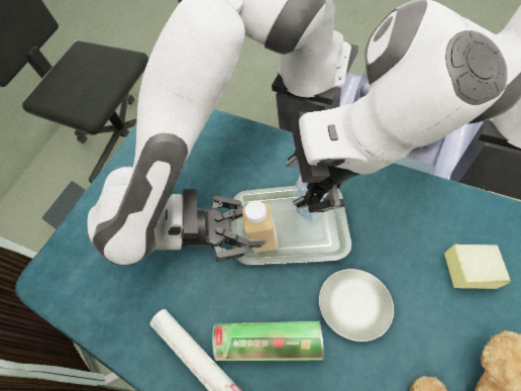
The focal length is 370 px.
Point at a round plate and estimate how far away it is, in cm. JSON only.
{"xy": [355, 297], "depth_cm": 71.8}
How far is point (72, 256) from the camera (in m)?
0.92
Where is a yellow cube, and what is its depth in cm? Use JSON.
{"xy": [478, 269], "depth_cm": 64.2}
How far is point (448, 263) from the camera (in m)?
0.70
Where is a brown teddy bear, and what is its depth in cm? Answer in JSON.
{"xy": [505, 354], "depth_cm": 52.3}
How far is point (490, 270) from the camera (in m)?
0.64
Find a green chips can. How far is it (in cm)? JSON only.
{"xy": [240, 348], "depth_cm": 66.5}
